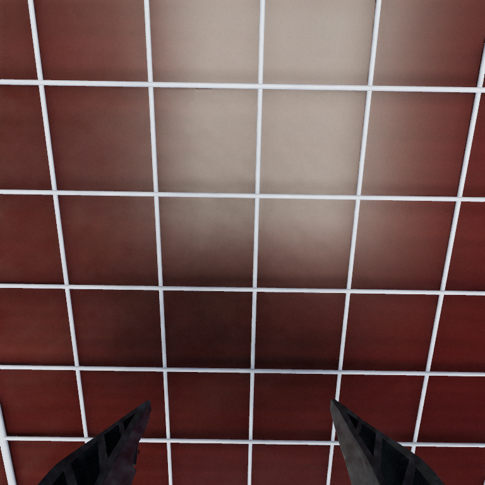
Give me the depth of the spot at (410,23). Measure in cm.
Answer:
17.3
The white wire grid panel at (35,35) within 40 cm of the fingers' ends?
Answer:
yes
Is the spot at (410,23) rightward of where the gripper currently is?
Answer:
yes
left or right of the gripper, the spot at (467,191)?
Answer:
right
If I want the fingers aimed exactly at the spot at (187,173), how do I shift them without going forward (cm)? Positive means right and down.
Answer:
(-2.6, -7.5)
